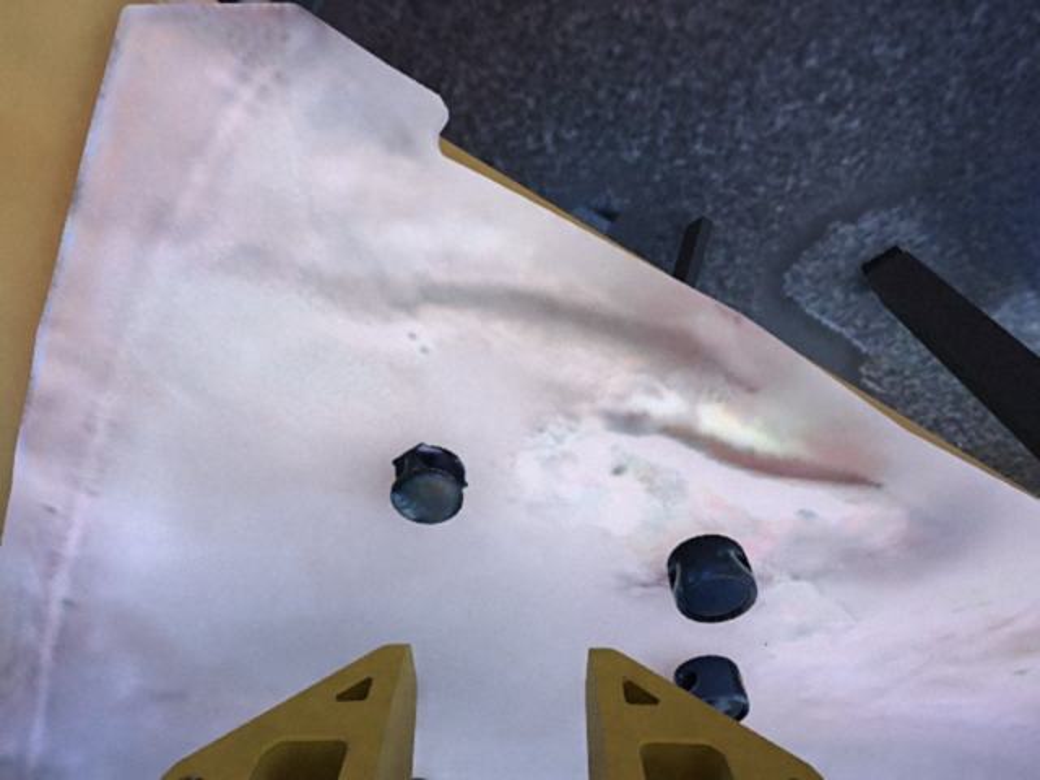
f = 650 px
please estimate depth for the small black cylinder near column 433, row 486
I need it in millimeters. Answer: 114 millimeters.
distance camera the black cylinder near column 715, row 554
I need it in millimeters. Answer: 128 millimeters.
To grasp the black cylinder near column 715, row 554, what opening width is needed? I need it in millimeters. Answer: 17 millimeters.
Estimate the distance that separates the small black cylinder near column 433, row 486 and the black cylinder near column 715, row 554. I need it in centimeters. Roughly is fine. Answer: 6 centimeters.
